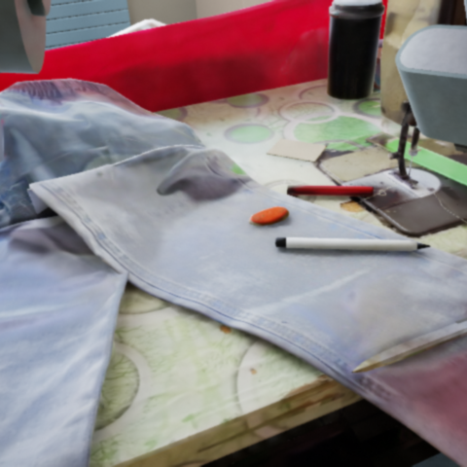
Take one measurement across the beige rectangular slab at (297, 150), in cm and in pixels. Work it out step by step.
Actual span ≈ 6.4 cm
Edges: (273, 146), (320, 154)
Apparent span = √((320 - 273)² + (154 - 146)²) = 48 px
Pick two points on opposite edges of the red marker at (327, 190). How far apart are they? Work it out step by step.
Actual span ≈ 9.1 cm
Edges: (287, 190), (373, 191)
Apparent span = √((373 - 287)² + (191 - 190)²) = 86 px
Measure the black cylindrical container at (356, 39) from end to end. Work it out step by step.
Actual span ≈ 11.6 cm
Edges: (352, 99), (355, 19)
Apparent span = √((355 - 352)² + (99 - 19)²) = 80 px
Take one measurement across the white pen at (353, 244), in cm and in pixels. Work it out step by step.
Actual span ≈ 13.6 cm
Edges: (275, 242), (430, 246)
Apparent span = √((430 - 275)² + (246 - 242)²) = 155 px
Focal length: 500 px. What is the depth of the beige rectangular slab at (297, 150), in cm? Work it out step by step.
Depth = focal length × actual span / apparent span = 500 × 6.4 / 48 = 66.7 cm
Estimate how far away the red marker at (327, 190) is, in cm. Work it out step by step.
Depth = focal length × actual span / apparent span = 500 × 9.1 / 86 = 52.9 cm
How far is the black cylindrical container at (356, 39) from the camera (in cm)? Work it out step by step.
Depth = focal length × actual span / apparent span = 500 × 11.6 / 80 = 72.5 cm
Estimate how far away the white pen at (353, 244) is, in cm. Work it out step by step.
Depth = focal length × actual span / apparent span = 500 × 13.6 / 155 = 43.9 cm
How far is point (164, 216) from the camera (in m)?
0.51
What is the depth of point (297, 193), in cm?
53.9
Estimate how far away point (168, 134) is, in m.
0.64
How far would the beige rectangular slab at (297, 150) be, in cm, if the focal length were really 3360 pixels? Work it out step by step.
Depth = focal length × actual span / apparent span = 3360 × 6.4 / 48 = 448.0 cm
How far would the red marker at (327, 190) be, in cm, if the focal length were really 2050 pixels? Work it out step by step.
Depth = focal length × actual span / apparent span = 2050 × 9.1 / 86 = 216.9 cm
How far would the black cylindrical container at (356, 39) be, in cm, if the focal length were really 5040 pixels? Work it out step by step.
Depth = focal length × actual span / apparent span = 5040 × 11.6 / 80 = 730.8 cm
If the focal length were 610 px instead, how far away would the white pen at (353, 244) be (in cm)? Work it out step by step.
Depth = focal length × actual span / apparent span = 610 × 13.6 / 155 = 53.5 cm
